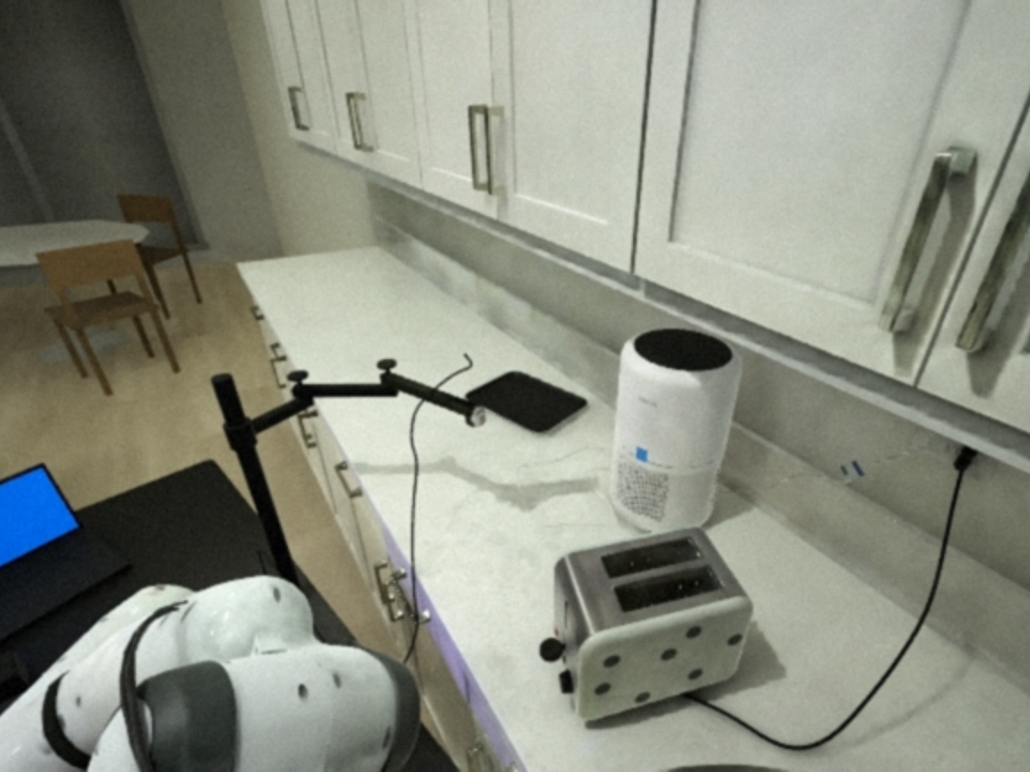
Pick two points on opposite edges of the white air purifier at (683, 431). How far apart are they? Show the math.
True size ≈ 20.6 cm
Opposite edges: (615, 426), (727, 435)
Size in the image = √((727 - 615)² + (435 - 426)²) = 112 px
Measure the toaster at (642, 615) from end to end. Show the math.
True size ≈ 28.9 cm
Opposite edges: (540, 647), (741, 586)
Size in the image = √((741 - 540)² + (647 - 586)²) = 210 px
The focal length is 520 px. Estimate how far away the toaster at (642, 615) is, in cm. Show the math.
Distance = focal length · true size / size in the image = 520 · 28.9 / 210 = 71.6 cm
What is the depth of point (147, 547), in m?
1.194
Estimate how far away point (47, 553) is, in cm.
115.2
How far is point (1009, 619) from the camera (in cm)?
76.7
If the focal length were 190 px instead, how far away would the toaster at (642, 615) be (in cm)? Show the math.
Distance = focal length · true size / size in the image = 190 · 28.9 / 210 = 26.1 cm
